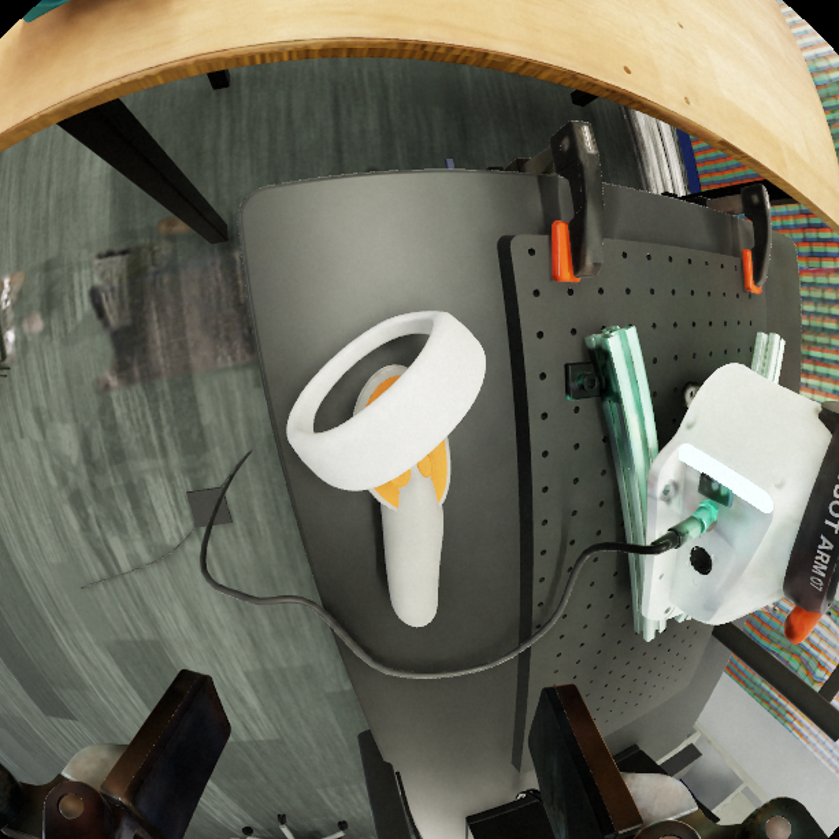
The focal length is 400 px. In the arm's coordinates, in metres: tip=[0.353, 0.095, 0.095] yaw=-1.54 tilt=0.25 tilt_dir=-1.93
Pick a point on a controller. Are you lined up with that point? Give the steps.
Controller: pixel (445, 378)
Going straight down, the gripper lands at: (334, 466)
Offset right in the image ≈ 0.039 m
Offset up in the image ≈ 0.060 m
Image right, in the arm's axes = (cos(yaw), sin(yaw)) = (cos(-1.54), sin(-1.54)) = (0.031, -1.000)
Image up, in the arm's axes = (-sin(yaw), cos(yaw)) = (1.000, 0.031)
Move = offset right × image right + offset up × image up = 0.039 × (0.031, -1.000) + 0.060 × (1.000, 0.031) = (0.061, -0.037) m
New position = tip + move = (0.353, 0.095) + (0.061, -0.037) = (0.414, 0.058) m
Length of the move = √(0.061² + (-0.037)²) = 0.071 m
Lined up (within 0.02 m)? 0.071 ≥ 0.02, so no
